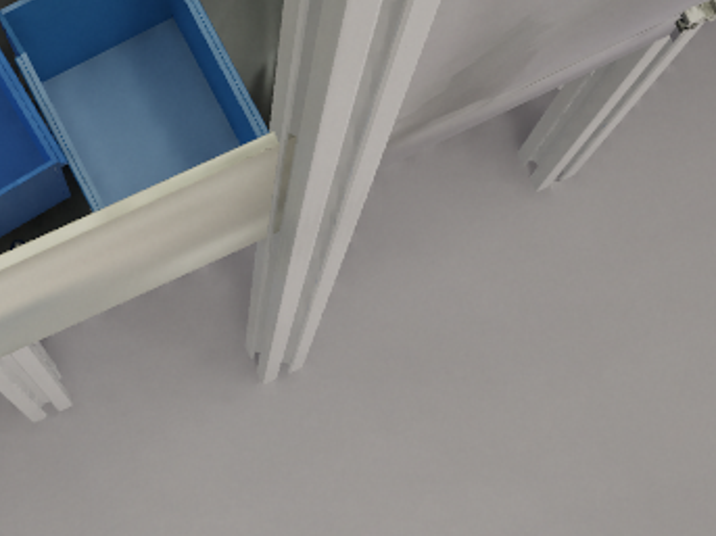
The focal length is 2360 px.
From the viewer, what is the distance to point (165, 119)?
4.482ft

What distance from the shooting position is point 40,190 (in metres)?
1.29

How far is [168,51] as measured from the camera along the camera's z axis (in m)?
1.37

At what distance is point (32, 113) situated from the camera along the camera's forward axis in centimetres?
125.1

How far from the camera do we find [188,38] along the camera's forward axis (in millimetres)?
1349

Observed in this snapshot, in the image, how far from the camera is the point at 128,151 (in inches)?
53.63
